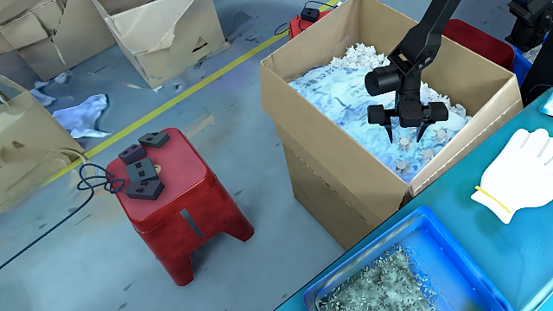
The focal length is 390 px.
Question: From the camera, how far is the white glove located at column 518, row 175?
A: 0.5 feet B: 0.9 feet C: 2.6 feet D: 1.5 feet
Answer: C

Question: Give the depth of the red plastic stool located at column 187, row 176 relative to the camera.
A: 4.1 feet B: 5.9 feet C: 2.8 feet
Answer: A

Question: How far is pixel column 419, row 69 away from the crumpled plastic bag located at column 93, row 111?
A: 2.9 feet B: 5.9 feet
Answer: B

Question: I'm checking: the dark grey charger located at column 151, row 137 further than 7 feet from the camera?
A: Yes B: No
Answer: B

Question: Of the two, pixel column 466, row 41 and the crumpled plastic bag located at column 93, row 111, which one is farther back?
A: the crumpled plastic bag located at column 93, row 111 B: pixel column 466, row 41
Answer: A

